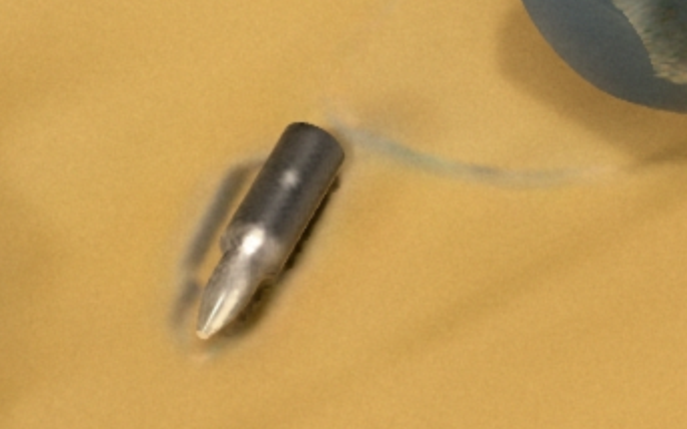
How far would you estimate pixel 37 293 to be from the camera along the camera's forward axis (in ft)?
1.803

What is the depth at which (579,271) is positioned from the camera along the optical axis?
1.781ft

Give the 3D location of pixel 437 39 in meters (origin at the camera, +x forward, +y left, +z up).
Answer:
(0.565, -0.009, 0.017)

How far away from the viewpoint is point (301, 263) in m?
0.548

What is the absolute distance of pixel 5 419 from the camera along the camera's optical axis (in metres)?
0.540

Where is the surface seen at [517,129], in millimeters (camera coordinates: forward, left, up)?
(556, -17, 8)

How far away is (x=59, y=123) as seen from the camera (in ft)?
1.849

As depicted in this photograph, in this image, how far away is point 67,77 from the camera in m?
0.567

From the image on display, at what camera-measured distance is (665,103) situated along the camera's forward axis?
54.2 centimetres

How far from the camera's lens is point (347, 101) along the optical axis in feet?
1.839

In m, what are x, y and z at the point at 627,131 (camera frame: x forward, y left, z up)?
(0.554, -0.028, 0.008)

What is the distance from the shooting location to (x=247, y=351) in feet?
1.777
